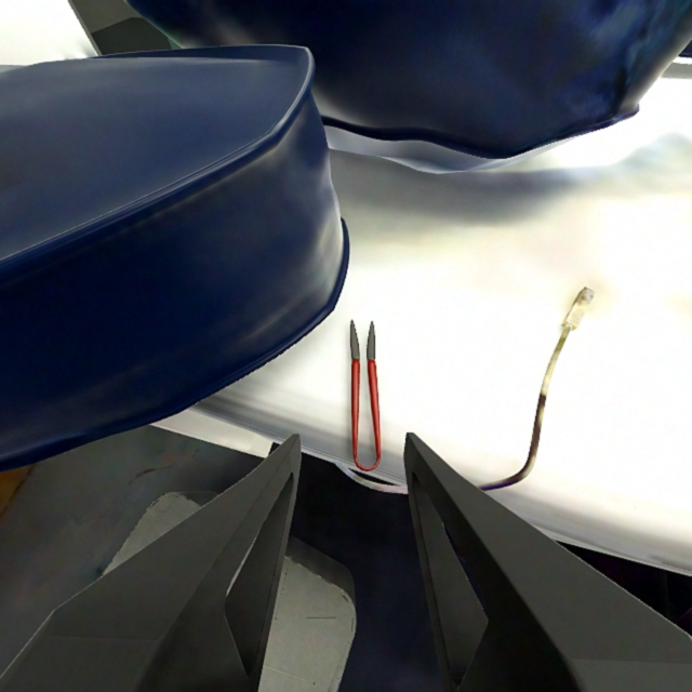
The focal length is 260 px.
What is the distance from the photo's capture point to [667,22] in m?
0.15

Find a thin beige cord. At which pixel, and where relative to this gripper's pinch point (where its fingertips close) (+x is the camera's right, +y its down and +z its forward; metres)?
(583, 297), offset (0.188, -0.080, 0.097)

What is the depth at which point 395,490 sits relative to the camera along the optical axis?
0.15 meters

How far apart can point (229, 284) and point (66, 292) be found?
0.04m

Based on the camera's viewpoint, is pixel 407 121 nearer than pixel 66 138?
No

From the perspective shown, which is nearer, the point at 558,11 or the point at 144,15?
the point at 558,11

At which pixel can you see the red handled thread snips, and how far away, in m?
(355,391), 0.168 m

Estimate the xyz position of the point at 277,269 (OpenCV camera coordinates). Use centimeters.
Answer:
(-2.9, -3.2, 11.0)

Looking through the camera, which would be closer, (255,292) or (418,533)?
(418,533)

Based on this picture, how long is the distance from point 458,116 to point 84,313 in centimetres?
28.2

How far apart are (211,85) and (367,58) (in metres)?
0.14

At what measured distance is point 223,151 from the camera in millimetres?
86

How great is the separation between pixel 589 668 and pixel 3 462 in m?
0.21

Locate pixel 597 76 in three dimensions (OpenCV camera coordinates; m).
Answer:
(0.168, -0.180, 0.172)

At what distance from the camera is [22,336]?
6.6 cm

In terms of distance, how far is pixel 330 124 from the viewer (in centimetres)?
29.0

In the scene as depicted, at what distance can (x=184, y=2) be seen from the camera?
0.732 feet

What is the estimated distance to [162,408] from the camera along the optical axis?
127 millimetres

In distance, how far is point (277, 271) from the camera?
110 mm
